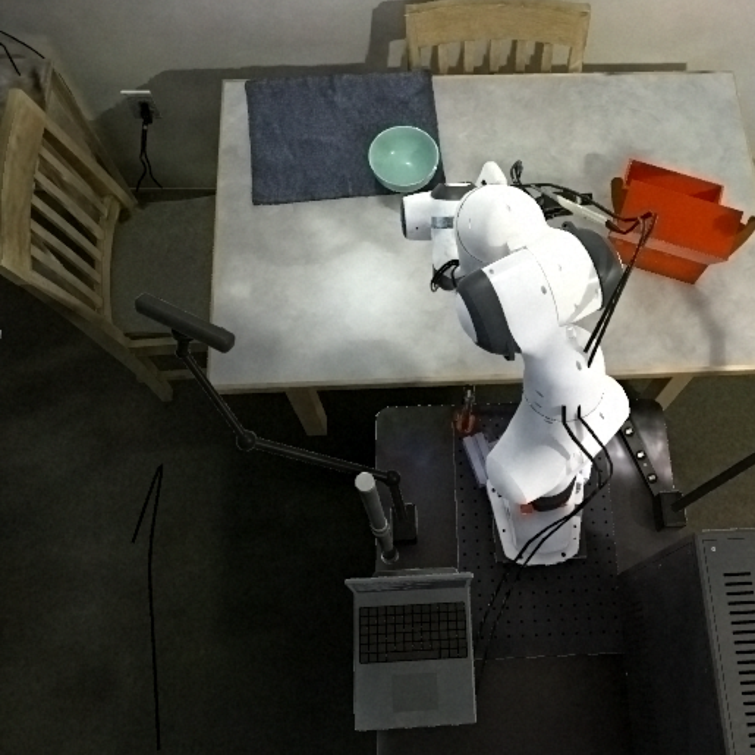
How far from the camera would you say the mint green bowl at x=403, y=157 is in feet? Just the number.
=> 6.4
Edge to edge, how wide is the mint green bowl at x=403, y=157 in feet? Just the number.
=> 0.5
Please tell me whether the wooden chair at x=137, y=249 or the orange cardboard box at x=698, y=233 is farther from the camera.
=> wooden chair
